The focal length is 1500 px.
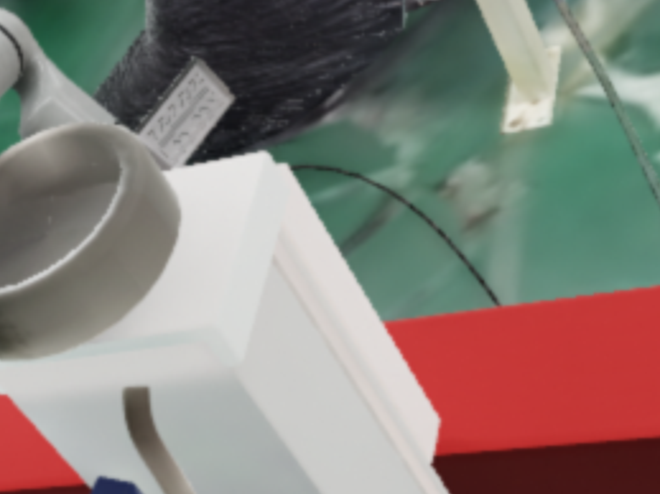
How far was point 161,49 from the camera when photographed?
1466 millimetres

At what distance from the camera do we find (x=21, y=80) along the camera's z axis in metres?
1.112

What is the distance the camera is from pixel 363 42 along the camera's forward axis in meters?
1.477

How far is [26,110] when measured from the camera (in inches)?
43.02

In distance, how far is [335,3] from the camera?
1447 mm

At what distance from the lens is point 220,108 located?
1052 mm
